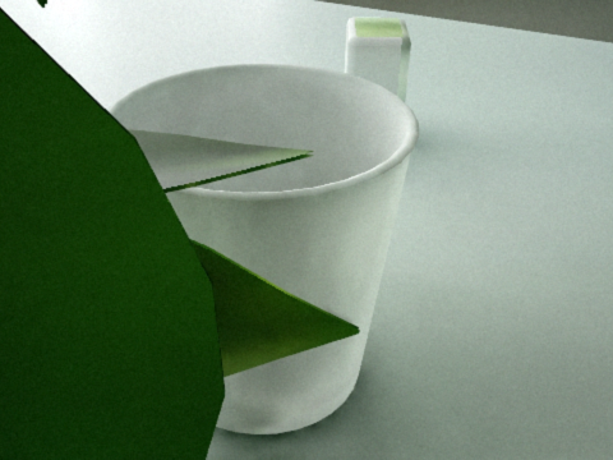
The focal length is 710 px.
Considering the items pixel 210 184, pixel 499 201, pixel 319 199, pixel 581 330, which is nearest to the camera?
pixel 319 199

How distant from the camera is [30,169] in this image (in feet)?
0.212

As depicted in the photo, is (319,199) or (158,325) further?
(319,199)

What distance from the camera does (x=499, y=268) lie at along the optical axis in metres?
0.278

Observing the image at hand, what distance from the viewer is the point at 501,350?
0.239m

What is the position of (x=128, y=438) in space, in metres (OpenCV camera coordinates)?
(-0.019, 0.023, 0.076)

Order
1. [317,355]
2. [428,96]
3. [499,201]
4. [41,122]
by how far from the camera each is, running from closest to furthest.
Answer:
[41,122] → [317,355] → [499,201] → [428,96]

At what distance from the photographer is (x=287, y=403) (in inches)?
7.73

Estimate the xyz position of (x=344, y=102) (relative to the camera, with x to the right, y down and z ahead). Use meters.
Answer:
(0.011, -0.038, 0.212)

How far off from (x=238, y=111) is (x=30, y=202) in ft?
0.524

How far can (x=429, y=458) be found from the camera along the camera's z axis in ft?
0.659

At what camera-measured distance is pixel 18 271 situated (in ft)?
0.221

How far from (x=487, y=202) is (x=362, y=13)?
0.985 ft

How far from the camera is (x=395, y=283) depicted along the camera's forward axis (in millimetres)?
269

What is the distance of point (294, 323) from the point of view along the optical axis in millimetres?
110

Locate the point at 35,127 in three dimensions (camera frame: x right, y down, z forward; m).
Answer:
(-0.025, -0.009, 0.064)

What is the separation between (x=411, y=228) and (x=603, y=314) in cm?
8.3

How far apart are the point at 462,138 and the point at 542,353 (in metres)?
0.165

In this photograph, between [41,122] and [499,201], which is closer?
[41,122]

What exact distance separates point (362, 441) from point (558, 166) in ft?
0.669

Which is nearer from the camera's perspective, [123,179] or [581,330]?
[123,179]

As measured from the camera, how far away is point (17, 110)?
2.51 inches

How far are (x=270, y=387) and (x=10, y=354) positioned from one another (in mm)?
125
